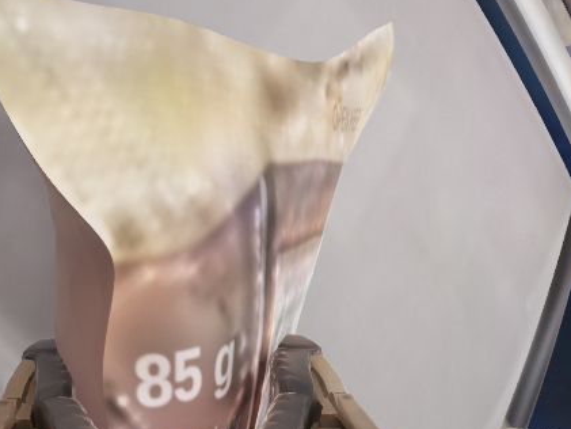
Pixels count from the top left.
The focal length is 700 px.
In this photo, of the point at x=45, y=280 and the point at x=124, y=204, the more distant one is the point at x=45, y=280.
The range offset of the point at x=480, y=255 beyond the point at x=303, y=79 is 301 millimeters.
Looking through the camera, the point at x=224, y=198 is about 155 millimeters away.
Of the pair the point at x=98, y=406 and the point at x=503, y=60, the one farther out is the point at x=503, y=60.
